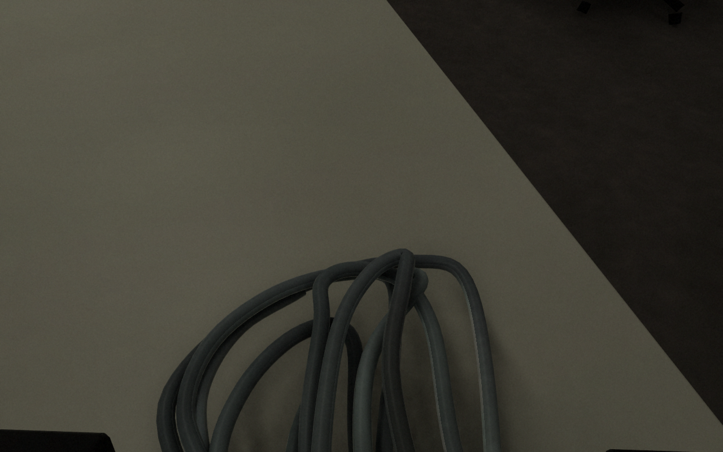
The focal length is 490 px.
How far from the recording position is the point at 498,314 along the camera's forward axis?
25.3cm

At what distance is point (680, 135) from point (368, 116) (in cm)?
153.8

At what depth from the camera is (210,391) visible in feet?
0.760

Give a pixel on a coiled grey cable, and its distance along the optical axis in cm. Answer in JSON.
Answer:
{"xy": [392, 414], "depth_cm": 15.7}

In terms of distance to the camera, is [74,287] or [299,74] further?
[299,74]

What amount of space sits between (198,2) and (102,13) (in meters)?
0.111

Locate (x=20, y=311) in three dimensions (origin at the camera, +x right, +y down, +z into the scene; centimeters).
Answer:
(-19.1, 4.7, 27.1)

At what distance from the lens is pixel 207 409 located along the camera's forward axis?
225 millimetres

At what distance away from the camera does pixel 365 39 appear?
0.484 metres

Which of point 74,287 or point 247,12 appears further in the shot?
point 247,12

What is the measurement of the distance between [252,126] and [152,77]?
141mm

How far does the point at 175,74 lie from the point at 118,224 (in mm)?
197

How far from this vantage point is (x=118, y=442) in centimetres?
21.7

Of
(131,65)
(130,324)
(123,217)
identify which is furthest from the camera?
(131,65)

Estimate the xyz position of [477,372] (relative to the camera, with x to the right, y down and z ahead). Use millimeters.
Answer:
(55, 70, 231)

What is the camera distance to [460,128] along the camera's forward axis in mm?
370

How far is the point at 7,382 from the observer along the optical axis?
0.241 metres

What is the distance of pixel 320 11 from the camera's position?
0.539 metres
